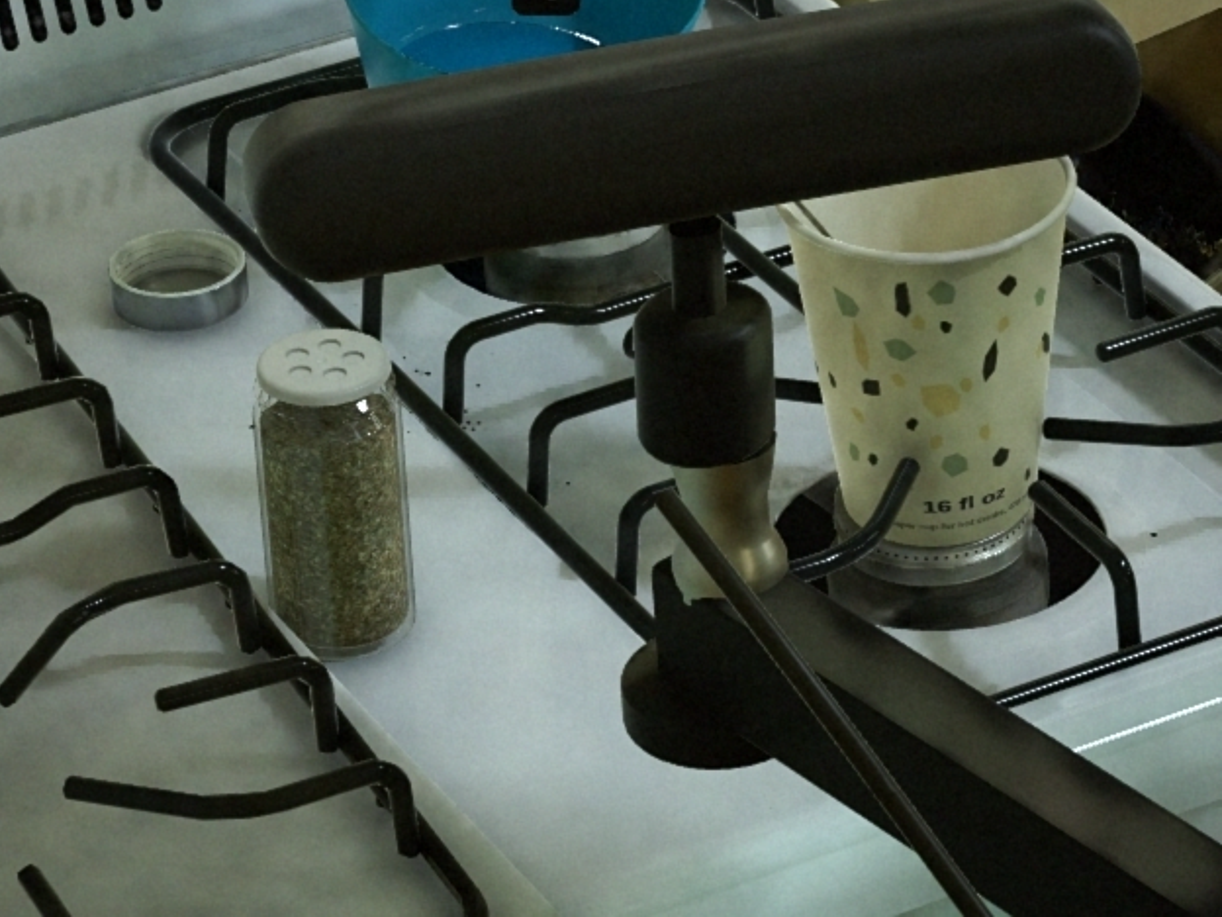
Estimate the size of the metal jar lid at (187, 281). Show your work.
Actual size ≈ 4.5 cm
Opposite edges: (109, 281), (248, 281)
Size in pixels = 248 − 109 = 139 px
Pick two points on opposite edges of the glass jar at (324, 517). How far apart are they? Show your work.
Actual size ≈ 4.3 cm
Opposite edges: (260, 522), (409, 511)
Size in pixels = √((409 − 260)² + (522 − 511)²) = 149 px
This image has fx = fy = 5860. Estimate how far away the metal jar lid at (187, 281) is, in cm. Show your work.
Depth = focal length × actual size ÷ size in pixels = 5860 × 4.5 ÷ 139 = 189.7 cm
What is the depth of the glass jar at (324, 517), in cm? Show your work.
Depth = focal length × actual size ÷ size in pixels = 5860 × 4.3 ÷ 149 = 169.1 cm
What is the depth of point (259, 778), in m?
1.633
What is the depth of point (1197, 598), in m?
1.763
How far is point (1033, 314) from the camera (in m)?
1.722
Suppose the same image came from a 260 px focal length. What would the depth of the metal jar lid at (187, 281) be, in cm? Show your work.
Depth = focal length × actual size ÷ size in pixels = 260 × 4.5 ÷ 139 = 8.4 cm
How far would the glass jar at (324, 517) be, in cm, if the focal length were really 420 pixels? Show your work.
Depth = focal length × actual size ÷ size in pixels = 420 × 4.3 ÷ 149 = 12.1 cm
